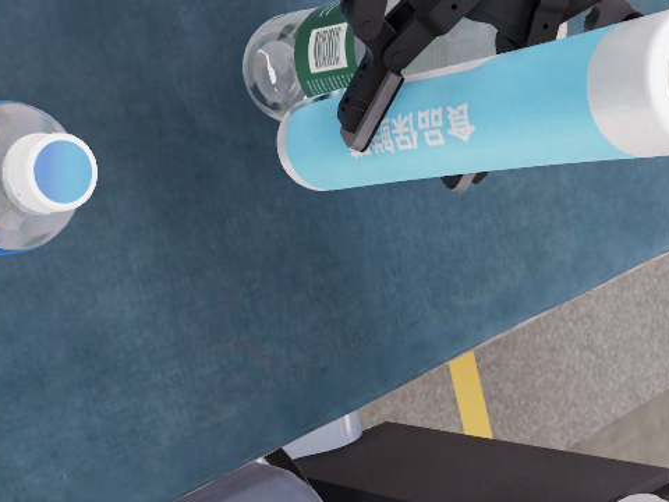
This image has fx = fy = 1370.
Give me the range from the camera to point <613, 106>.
17 inches.

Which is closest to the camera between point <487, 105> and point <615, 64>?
Point <615, 64>.

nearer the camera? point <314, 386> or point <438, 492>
Point <314, 386>.

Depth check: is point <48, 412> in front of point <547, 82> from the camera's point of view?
No.

